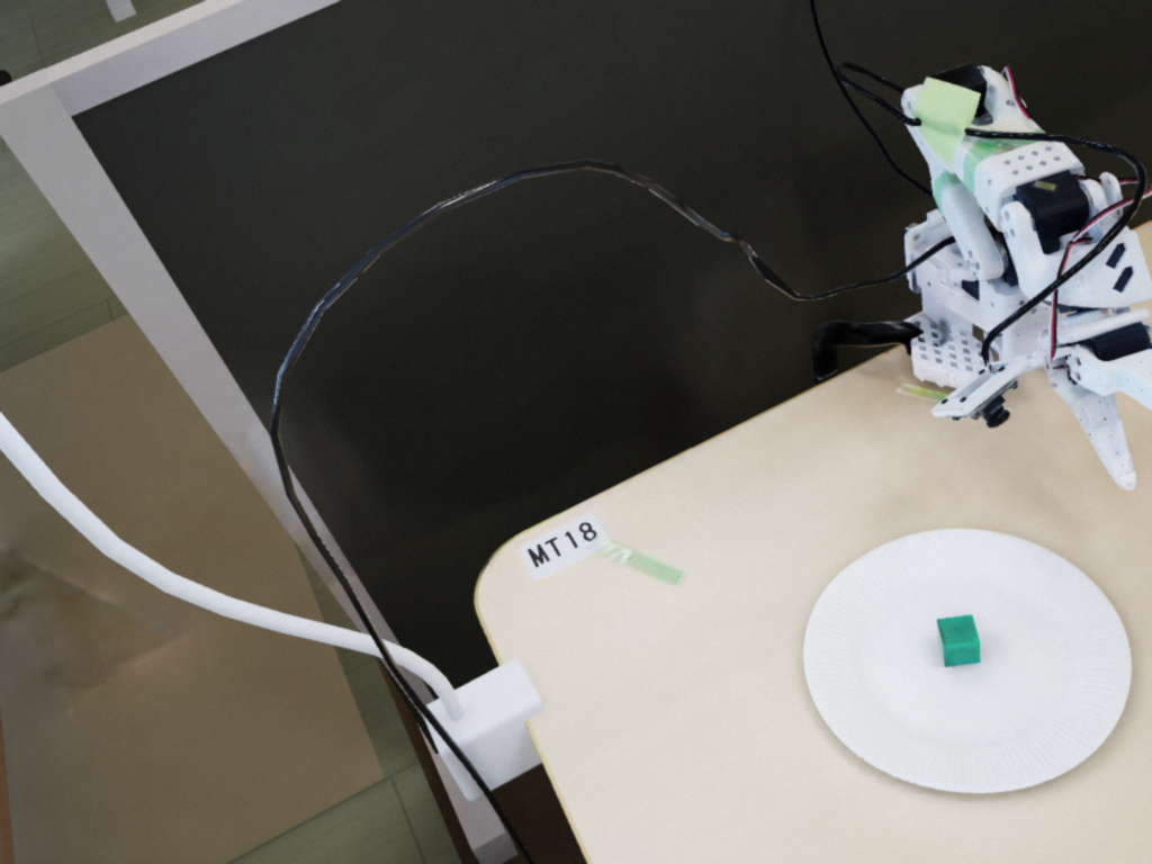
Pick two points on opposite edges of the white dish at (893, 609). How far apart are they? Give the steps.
True size ≈ 17.7 cm
Opposite edges: (804, 660), (1130, 660)
Size in pixels = 1130 − 804 = 326 px
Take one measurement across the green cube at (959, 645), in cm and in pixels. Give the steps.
True size ≈ 2.8 cm
Opposite edges: (955, 616), (962, 664)
Size in pixels = √((962 − 955)² + (664 − 616)²) = 49 px
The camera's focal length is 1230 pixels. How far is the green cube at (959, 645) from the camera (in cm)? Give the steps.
Distance = focal length × true size / size in pixels = 1230 × 2.8 / 49 = 70.3 cm
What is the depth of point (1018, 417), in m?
0.83
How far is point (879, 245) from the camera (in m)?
1.39
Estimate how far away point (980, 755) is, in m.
0.66
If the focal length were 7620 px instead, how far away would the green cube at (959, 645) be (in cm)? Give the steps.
Distance = focal length × true size / size in pixels = 7620 × 2.8 / 49 = 435.4 cm
